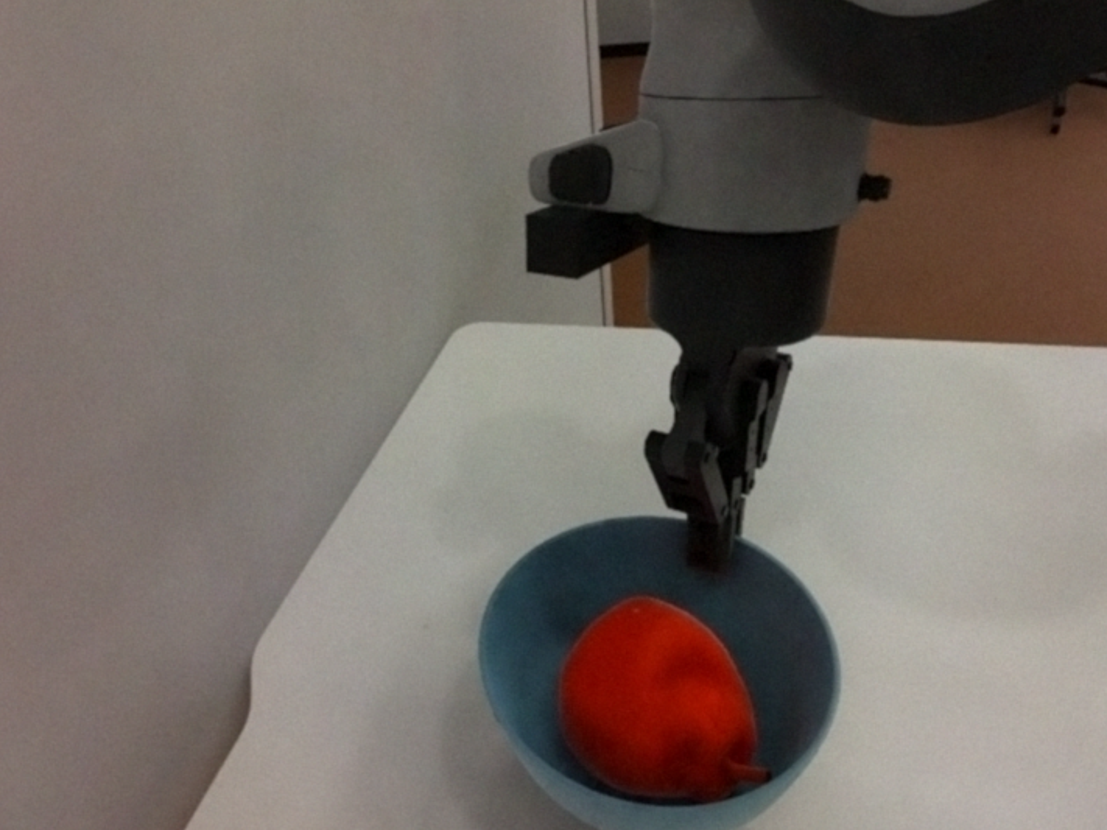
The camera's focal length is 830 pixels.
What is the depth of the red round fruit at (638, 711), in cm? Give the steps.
Actual size: about 8.1 cm
Opposite edges: (565, 738), (739, 676)
Size in the image = sqrt((739 - 565)^2 + (738 - 676)^2) = 185 px
Depth = focal length * actual size / size in the image = 830 * 8.1 / 185 = 36.3 cm
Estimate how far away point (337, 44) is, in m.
0.558
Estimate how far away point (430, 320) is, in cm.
74.3
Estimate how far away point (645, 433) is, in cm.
63.1
